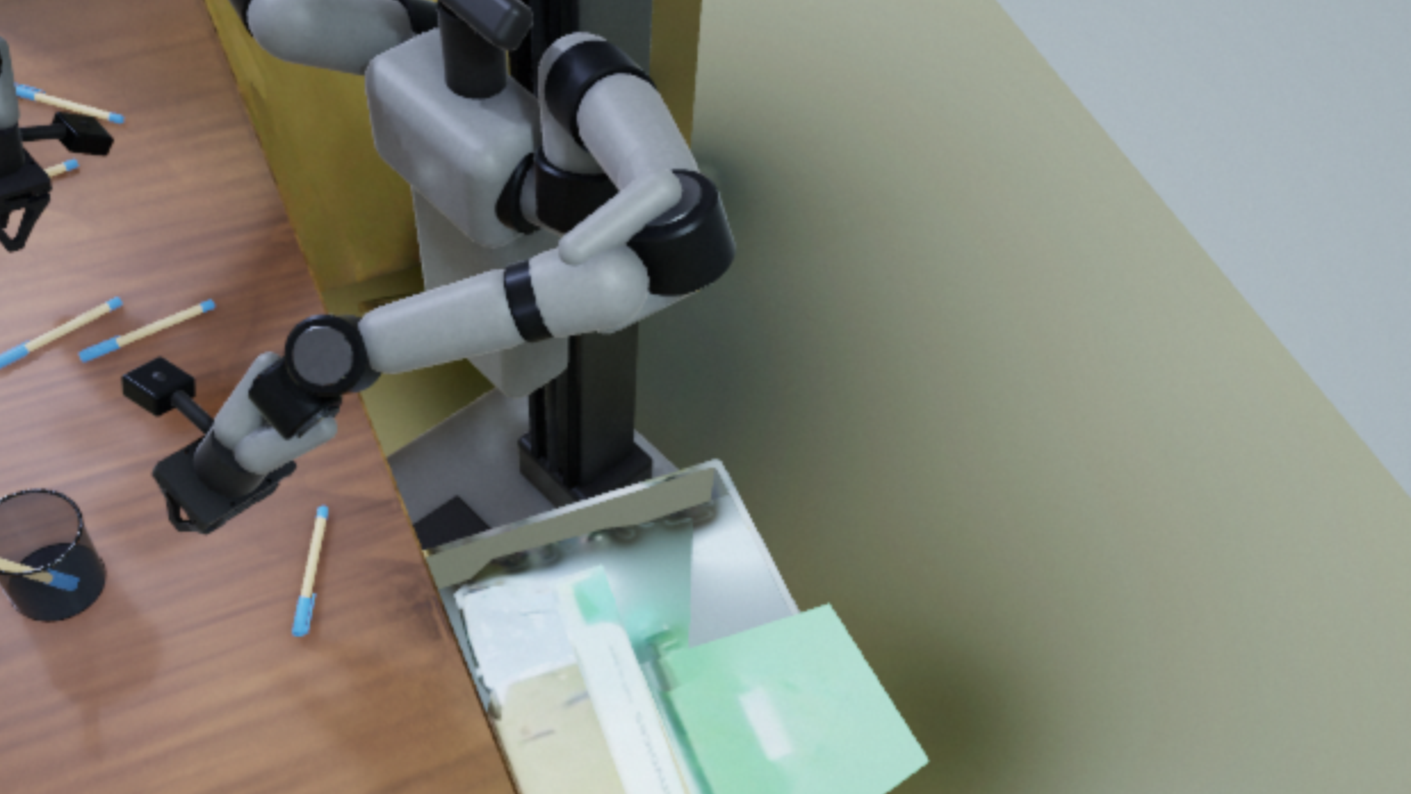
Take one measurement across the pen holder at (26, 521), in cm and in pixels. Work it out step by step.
Real span ~ 12.3 cm
Edges: (5, 495), (78, 613)
Span in the image = sqrt((78 - 5)**2 + (613 - 495)**2) = 139 px
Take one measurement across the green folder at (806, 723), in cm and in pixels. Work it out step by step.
Real span ~ 21.8 cm
Edges: (682, 775), (886, 691)
Span in the image = sqrt((886 - 682)**2 + (775 - 691)**2) = 221 px
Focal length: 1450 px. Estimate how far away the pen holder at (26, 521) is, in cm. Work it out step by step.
Depth = focal length * real span / span in the image = 1450 * 12.3 / 139 = 128.3 cm
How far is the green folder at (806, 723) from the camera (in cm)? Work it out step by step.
Depth = focal length * real span / span in the image = 1450 * 21.8 / 221 = 143.0 cm
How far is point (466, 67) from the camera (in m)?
1.35
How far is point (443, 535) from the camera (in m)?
2.05
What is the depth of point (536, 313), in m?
1.12
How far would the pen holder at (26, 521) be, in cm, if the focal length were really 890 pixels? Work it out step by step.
Depth = focal length * real span / span in the image = 890 * 12.3 / 139 = 78.8 cm
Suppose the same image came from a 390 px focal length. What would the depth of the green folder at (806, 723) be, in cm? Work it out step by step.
Depth = focal length * real span / span in the image = 390 * 21.8 / 221 = 38.5 cm
